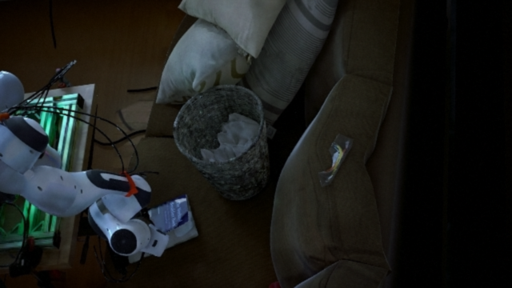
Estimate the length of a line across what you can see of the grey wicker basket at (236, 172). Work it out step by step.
Physical size ≈ 26.0 cm
Edges: (177, 147), (267, 138)
Size in pixels = √((267 − 177)² + (147 − 138)²) = 90 px
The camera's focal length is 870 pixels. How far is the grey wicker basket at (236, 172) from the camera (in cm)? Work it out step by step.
Depth = focal length × physical size ÷ size in pixels = 870 × 26.0 ÷ 90 = 251.3 cm
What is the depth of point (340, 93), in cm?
225.8
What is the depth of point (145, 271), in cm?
265.0
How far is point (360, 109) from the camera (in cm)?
223.6
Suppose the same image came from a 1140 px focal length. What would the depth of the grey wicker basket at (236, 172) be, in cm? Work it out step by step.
Depth = focal length × physical size ÷ size in pixels = 1140 × 26.0 ÷ 90 = 329.3 cm
